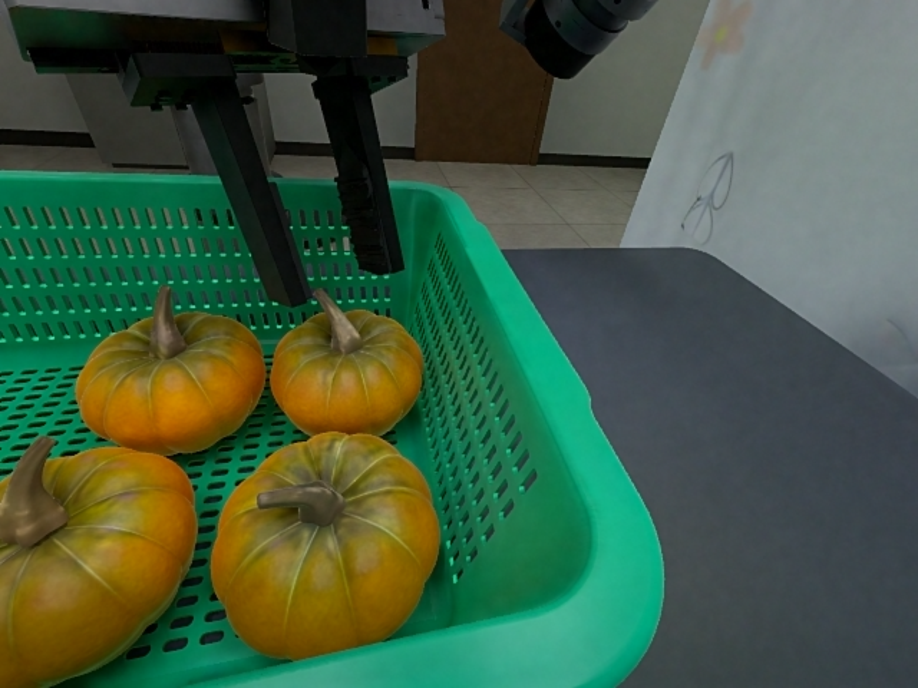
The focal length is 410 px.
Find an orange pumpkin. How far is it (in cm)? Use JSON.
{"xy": [353, 394], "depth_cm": 19.1}
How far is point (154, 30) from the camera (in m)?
0.13
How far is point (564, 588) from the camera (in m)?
0.09
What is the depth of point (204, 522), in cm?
18.4
